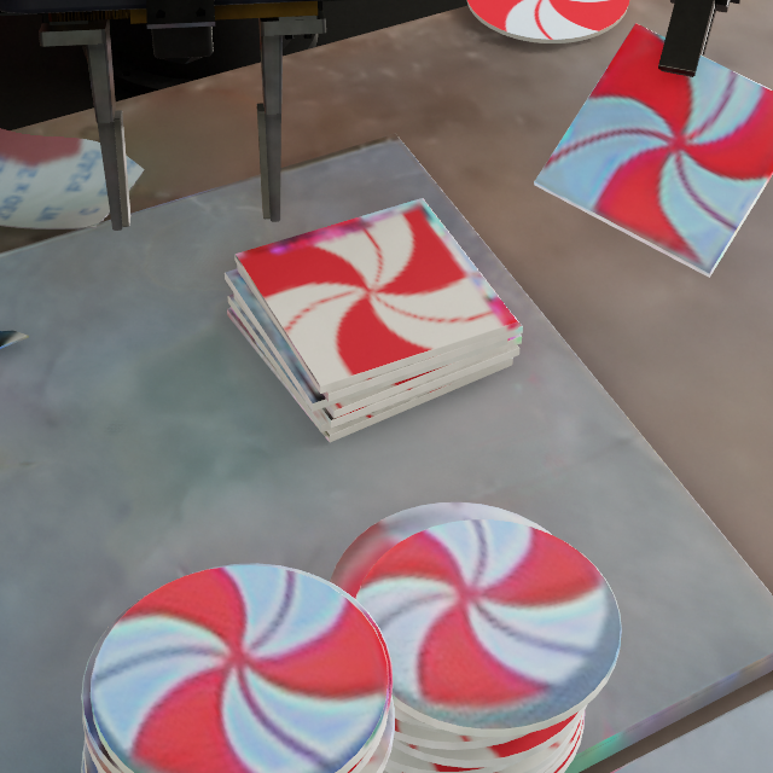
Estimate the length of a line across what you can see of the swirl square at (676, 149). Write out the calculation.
Physical size ≈ 10.0 cm
Edge pixels: (584, 101), (760, 194)
Size in pixels = √((760 − 584)² + (194 − 101)²) = 199 px
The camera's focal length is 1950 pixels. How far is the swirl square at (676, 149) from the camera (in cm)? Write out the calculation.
Distance = focal length × physical size ÷ size in pixels = 1950 × 10.0 ÷ 199 = 98.0 cm
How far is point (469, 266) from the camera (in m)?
0.924
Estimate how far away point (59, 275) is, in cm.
97.1
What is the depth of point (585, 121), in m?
0.983
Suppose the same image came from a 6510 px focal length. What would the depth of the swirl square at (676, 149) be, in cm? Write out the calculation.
Distance = focal length × physical size ÷ size in pixels = 6510 × 10.0 ÷ 199 = 327.1 cm
